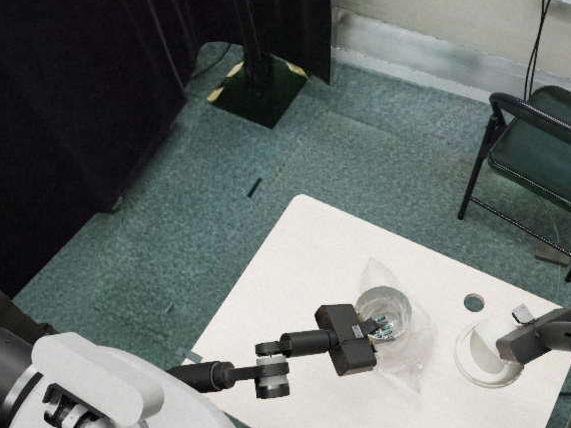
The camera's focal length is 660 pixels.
1. What is the distance between the camera and the clear plastic bag seen at [419, 340]? Report lengths in meters.
1.45 meters
2. Estimate depth: the point at [432, 153]. Report lengths in meters.
2.58 meters
3. How far away does the point at [328, 136] sit from the point where this was shot? Report lengths in meters.
2.69 meters
4. Where along the depth axis is the point at [97, 342], counting from the camera? Report lengths in meters.
2.36 meters
5. Estimate depth: the point at [476, 230]. Report lengths in meters.
2.38 meters
6. Depth of the point at [429, 49] from the viewer? Report lengths in meters.
2.60 meters
7. Is the point at [434, 204] in excess of 2 meters from the lens?
yes
8. Estimate the real-world distance between the point at [429, 49] and the point at [97, 342]. Report lengths in meters.
1.69 meters
